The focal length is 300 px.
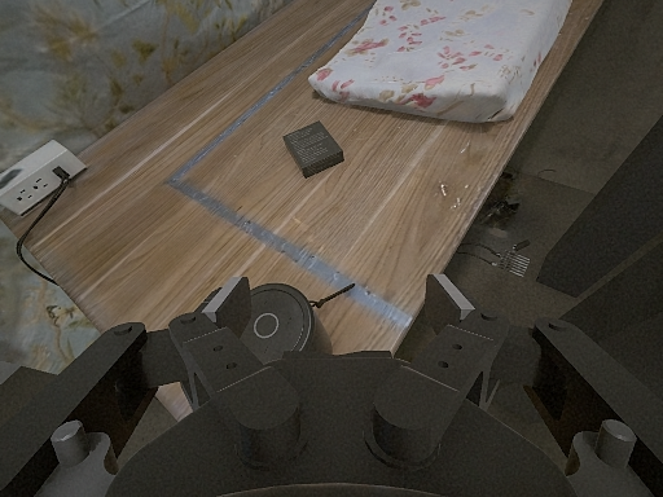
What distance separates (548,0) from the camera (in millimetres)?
519

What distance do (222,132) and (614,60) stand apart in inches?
51.08

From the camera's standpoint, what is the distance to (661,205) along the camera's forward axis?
0.74 metres

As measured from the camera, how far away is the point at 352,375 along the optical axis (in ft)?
0.25

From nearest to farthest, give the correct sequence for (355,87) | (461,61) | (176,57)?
(461,61) < (355,87) < (176,57)

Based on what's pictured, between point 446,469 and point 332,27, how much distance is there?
905 millimetres

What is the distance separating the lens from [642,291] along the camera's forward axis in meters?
0.42

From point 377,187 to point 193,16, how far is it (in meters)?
0.60

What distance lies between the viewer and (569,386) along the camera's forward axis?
78 millimetres

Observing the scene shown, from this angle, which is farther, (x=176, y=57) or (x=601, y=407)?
(x=176, y=57)

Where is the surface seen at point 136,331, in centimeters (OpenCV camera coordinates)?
(-6.2, 2.7, 9.7)

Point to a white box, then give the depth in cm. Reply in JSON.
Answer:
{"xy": [17, 197], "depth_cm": 52.9}

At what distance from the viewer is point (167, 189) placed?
1.707ft

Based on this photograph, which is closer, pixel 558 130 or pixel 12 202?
pixel 12 202

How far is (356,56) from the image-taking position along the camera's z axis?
1.944 feet

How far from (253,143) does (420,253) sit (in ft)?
1.20

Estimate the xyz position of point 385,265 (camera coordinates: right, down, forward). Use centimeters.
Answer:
(6.6, 2.2, 37.4)

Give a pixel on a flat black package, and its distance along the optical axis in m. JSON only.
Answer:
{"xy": [328, 153], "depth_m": 0.468}

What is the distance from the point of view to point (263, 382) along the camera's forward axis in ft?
0.21
